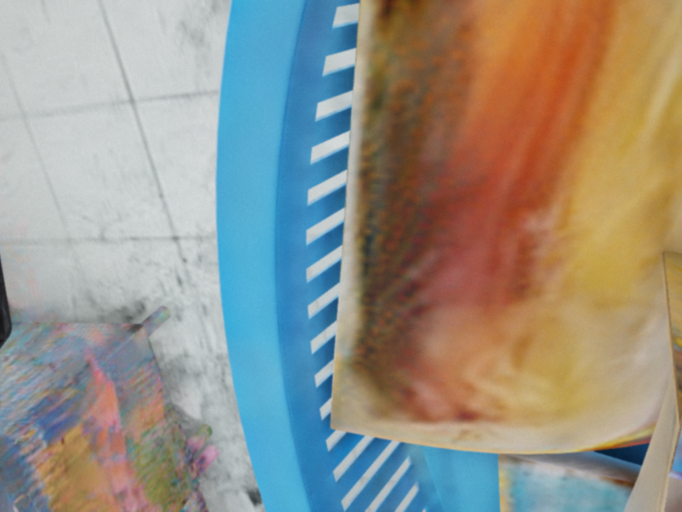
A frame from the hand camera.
- spatial distance the spot at pixel (237, 342) to the spot at pixel (63, 350) (cm): 169
- spatial distance the spot at pixel (498, 249) to the spot at pixel (95, 362) (cm): 161
- spatial distance the spot at pixel (304, 202) to the spot at pixel (592, 183) (cm): 4
- depth to the spot at pixel (592, 183) (cm): 12
- nearest to cam (the spot at pixel (63, 350)|the spot at pixel (281, 282)): spot at pixel (281, 282)
- camera-to-spot at pixel (498, 249) distance (cm): 13
